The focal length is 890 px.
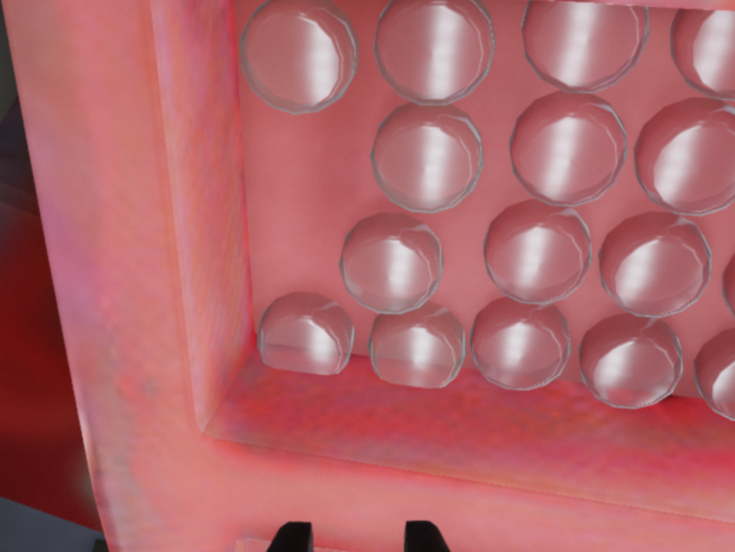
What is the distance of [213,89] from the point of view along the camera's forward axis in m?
0.107

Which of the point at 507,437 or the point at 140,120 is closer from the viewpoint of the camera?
the point at 140,120

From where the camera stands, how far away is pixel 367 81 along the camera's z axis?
0.112 meters

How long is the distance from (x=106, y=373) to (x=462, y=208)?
0.052 metres

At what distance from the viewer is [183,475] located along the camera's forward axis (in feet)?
0.406

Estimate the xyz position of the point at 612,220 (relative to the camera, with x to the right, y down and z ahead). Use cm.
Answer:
(3.2, -0.7, 11.8)

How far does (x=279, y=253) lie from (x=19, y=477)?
0.612 m

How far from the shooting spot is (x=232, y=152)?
116 mm

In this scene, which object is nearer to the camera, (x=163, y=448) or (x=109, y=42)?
(x=109, y=42)

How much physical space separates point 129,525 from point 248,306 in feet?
0.121

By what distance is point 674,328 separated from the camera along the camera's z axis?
0.126m

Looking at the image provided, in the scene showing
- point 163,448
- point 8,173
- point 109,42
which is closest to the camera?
point 109,42

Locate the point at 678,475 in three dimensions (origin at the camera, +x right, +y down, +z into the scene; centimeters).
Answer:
(4.2, 2.7, 11.9)

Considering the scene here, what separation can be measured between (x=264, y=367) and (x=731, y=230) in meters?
0.068

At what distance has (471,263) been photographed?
124mm

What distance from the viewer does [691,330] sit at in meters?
0.126

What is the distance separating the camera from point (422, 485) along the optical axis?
0.117 metres

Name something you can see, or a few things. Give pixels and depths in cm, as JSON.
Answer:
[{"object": "clear bead", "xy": [382, 281], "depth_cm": 12.1}]
